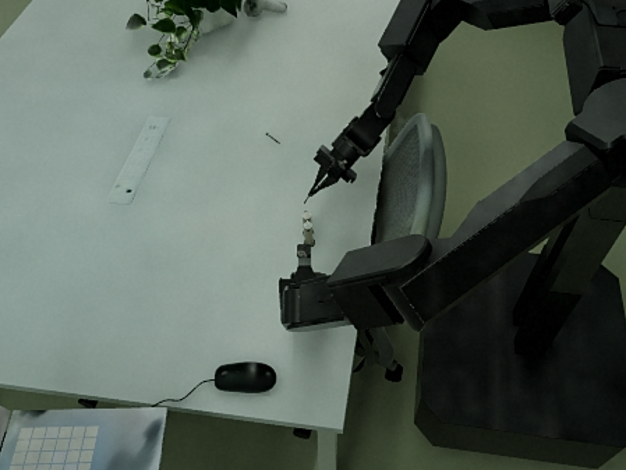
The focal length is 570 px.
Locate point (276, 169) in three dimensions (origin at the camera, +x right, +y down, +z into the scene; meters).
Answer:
(-0.090, -0.165, 1.441)

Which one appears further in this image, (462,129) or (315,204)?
(462,129)

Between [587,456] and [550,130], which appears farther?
[550,130]

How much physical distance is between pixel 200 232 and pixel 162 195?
0.504ft

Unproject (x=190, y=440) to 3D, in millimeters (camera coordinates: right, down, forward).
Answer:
(-377, 633, 1794)

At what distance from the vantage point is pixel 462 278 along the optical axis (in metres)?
0.751

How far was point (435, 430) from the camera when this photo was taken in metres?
1.602

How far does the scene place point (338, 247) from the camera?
1289 millimetres

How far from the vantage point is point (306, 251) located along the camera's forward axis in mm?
1065

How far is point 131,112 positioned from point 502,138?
1639 mm

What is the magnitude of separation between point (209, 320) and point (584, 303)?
1.180m

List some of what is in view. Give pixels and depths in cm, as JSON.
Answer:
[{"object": "black corded computer mouse", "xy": [250, 382], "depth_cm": 107.2}]

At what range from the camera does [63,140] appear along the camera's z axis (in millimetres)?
1535

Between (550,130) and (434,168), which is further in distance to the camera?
(550,130)

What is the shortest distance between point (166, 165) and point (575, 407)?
1.271 meters

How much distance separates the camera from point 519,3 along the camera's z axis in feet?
3.541

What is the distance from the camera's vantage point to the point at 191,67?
5.576 feet

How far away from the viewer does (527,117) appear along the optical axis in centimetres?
259.3
